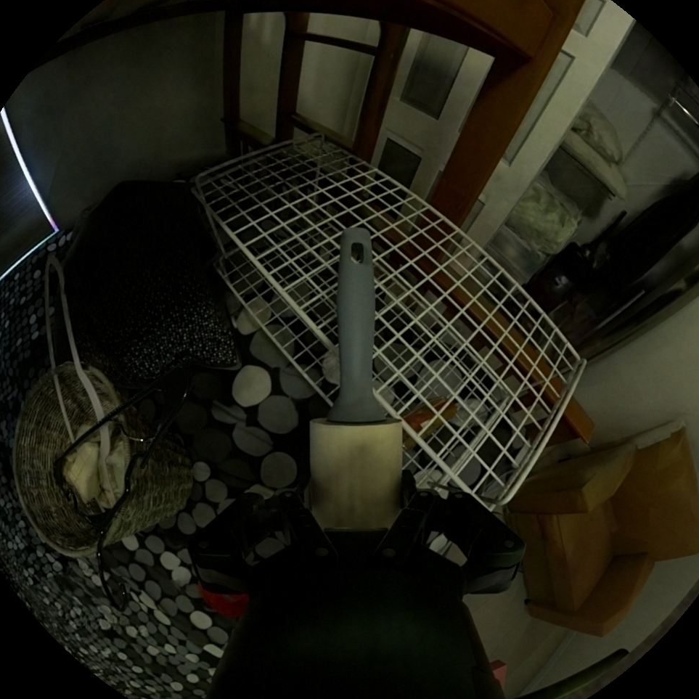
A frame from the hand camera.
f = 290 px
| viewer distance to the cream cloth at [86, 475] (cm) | 26.7 |
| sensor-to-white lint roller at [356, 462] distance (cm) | 15.7 |
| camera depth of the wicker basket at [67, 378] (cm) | 31.2 |
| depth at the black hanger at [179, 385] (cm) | 23.4 |
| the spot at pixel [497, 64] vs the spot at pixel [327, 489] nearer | spot at pixel [327, 489] |
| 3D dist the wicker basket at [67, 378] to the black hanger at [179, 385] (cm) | 30.5 |
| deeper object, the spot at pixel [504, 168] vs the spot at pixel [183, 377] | spot at pixel [504, 168] |
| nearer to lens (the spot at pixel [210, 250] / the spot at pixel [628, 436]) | spot at pixel [210, 250] |
